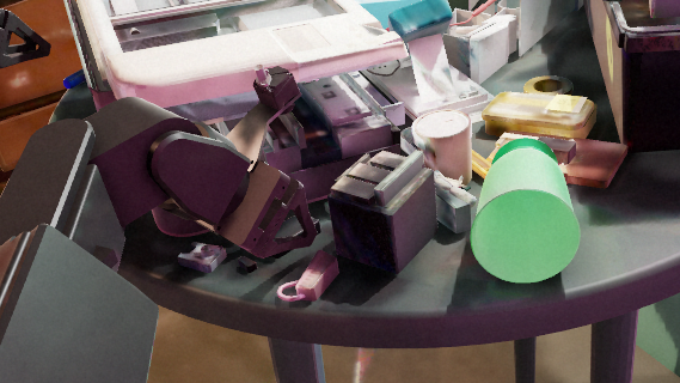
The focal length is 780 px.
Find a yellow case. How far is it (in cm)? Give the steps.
Position in the image: (565, 109)
Endpoints: (481, 113), (596, 116)
Apparent size = √((596 − 481)² + (116 − 113)²) = 115 px
Actual size ≈ 11.5 cm
Depth = focal length × actual size ÷ apparent size = 780 × 11.5 ÷ 115 = 78.0 cm
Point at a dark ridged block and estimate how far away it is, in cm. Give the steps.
Position in the image: (398, 194)
Endpoints: (378, 153), (386, 270)
Apparent size = √((386 − 378)² + (270 − 153)²) = 117 px
Actual size ≈ 10.3 cm
Depth = focal length × actual size ÷ apparent size = 780 × 10.3 ÷ 117 = 68.7 cm
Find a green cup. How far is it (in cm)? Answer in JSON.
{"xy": [535, 193], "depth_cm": 69.7}
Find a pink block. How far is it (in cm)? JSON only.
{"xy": [319, 280], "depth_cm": 62.9}
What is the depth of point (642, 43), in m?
0.67
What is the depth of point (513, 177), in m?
0.60
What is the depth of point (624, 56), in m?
0.70
